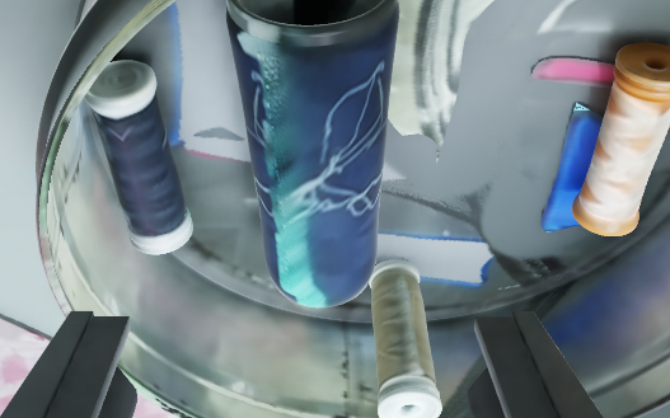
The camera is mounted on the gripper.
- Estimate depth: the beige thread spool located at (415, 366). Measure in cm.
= 24.5
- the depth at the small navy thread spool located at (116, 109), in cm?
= 20.4
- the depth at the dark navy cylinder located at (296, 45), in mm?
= 170
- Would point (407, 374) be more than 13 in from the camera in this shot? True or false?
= false
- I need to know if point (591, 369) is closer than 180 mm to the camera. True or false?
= false
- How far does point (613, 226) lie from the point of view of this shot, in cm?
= 23.9
